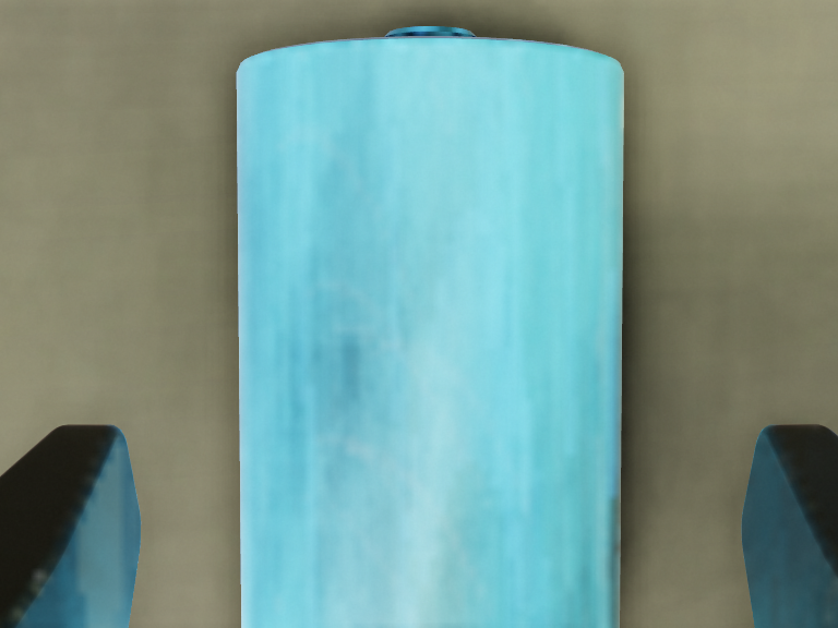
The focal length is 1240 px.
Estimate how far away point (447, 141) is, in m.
0.091
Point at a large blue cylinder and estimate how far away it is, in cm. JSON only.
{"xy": [408, 403], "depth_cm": 9.2}
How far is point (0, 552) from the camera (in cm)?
6.7
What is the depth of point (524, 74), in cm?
9.2
